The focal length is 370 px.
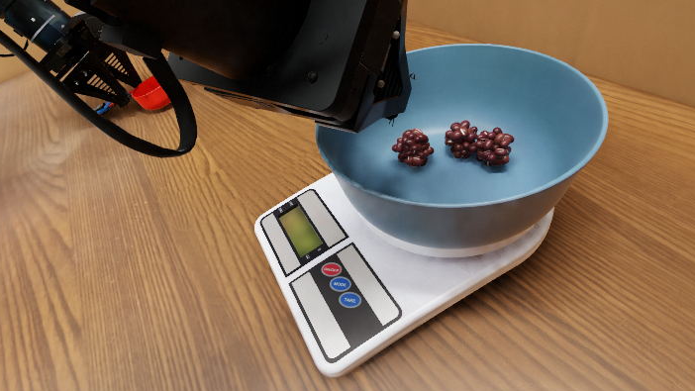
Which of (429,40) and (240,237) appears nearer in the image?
(240,237)

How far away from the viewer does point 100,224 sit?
0.38 meters

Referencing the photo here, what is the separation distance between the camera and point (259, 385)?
0.24 metres

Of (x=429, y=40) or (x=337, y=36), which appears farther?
(x=429, y=40)

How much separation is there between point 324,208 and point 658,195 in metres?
0.25

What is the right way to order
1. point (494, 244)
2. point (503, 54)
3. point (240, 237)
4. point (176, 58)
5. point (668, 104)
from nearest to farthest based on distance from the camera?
1. point (176, 58)
2. point (494, 244)
3. point (503, 54)
4. point (240, 237)
5. point (668, 104)

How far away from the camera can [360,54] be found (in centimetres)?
11.7

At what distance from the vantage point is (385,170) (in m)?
0.30

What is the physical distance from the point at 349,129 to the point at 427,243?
0.10 metres

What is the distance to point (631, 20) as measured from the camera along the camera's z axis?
353mm

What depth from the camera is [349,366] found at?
0.22 metres

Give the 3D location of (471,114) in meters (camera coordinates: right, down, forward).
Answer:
(0.101, -0.066, 0.307)

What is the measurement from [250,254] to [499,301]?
0.20 metres

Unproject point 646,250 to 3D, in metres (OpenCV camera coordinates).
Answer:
(0.202, 0.038, 0.258)

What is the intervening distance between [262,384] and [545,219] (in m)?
0.22

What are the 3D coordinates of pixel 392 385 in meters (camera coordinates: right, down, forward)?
(0.027, 0.115, 0.224)

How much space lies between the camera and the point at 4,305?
32.3cm

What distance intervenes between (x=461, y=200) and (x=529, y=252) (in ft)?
0.18

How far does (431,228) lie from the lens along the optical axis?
0.652 feet

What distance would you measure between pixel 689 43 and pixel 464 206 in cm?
31.2

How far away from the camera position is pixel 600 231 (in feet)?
0.90

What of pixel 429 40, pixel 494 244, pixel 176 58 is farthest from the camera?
pixel 429 40

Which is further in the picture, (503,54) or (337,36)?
(503,54)
